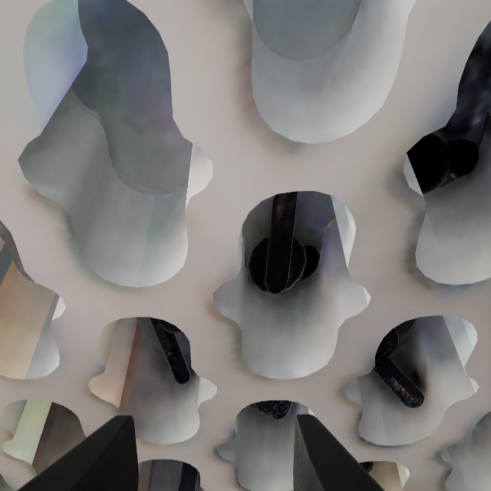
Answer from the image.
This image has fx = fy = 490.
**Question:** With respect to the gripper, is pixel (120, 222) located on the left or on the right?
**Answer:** Left, as far as I can tell.

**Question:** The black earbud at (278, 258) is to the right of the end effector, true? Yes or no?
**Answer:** yes

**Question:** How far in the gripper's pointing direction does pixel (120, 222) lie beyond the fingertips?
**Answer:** Around 4.5 centimetres forward.

